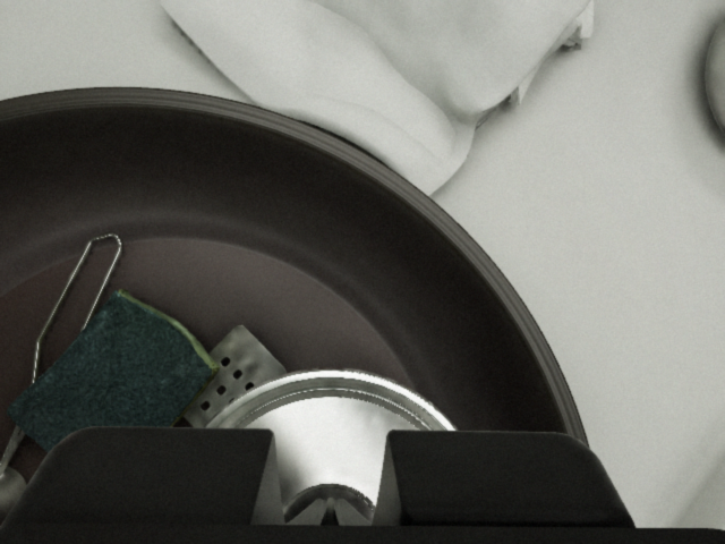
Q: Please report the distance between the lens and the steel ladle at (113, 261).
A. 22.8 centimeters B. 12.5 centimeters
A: A. 22.8 centimeters
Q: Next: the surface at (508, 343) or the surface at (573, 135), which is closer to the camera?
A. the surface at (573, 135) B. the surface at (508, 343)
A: B. the surface at (508, 343)
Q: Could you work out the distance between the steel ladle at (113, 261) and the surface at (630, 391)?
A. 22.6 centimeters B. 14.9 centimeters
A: A. 22.6 centimeters
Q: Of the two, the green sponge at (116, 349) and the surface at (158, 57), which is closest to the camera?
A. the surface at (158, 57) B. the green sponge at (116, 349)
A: B. the green sponge at (116, 349)
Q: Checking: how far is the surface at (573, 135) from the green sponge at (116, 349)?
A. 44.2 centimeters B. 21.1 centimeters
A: B. 21.1 centimeters
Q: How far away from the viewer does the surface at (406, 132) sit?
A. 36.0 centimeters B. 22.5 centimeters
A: B. 22.5 centimeters
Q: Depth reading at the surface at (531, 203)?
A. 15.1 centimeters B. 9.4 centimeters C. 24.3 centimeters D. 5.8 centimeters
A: C. 24.3 centimeters
